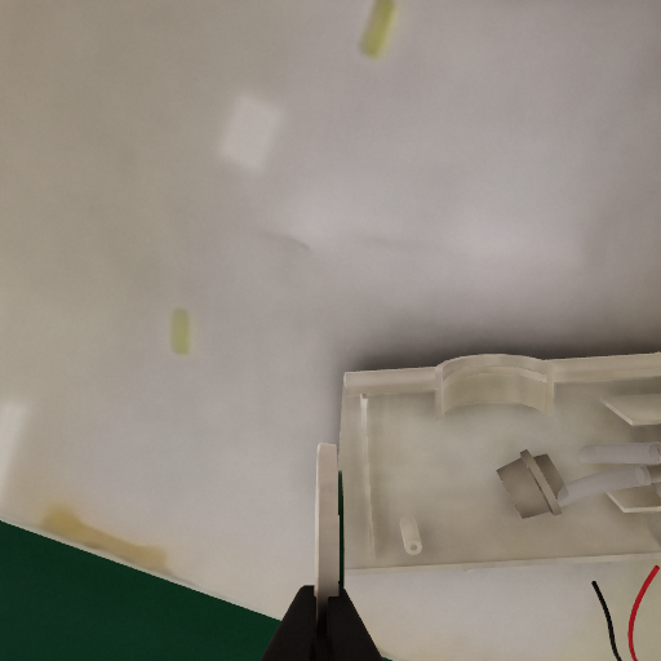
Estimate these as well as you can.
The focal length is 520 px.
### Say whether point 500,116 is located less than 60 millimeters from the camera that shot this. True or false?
False.

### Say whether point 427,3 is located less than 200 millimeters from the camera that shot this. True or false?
True.

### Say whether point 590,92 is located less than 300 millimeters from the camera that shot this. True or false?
True.

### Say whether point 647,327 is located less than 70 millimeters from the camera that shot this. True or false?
False.

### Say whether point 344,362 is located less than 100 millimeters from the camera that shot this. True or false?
False.

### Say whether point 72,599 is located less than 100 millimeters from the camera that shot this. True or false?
False.

